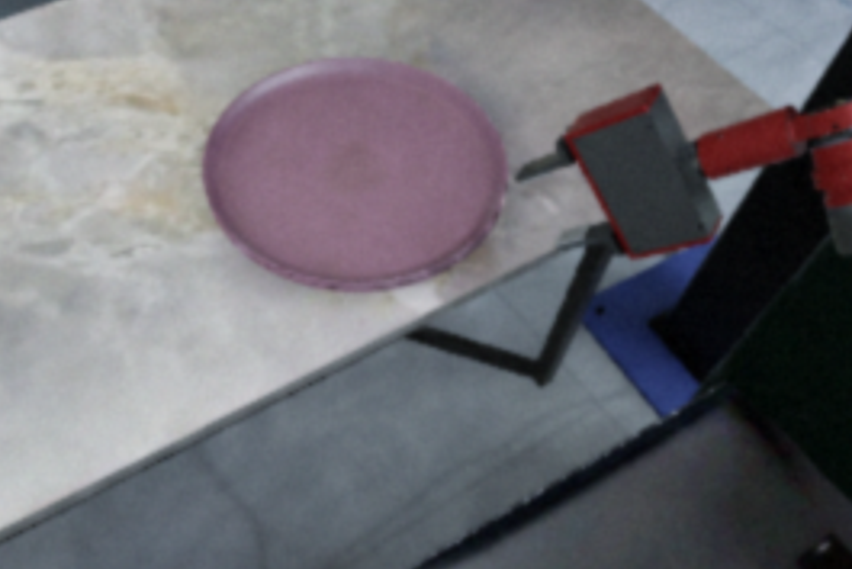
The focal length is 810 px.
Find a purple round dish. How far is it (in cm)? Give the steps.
Position in the image: (319, 155)
Endpoints: (202, 171), (507, 171)
Apparent size = 507 - 202 = 305 px
True size ≈ 35.2 cm
Distance from the camera = focal length * true size / apparent size = 810 * 35.2 / 305 = 93.5 cm
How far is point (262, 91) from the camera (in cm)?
100.6
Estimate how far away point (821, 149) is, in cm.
64.6
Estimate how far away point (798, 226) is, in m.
1.282
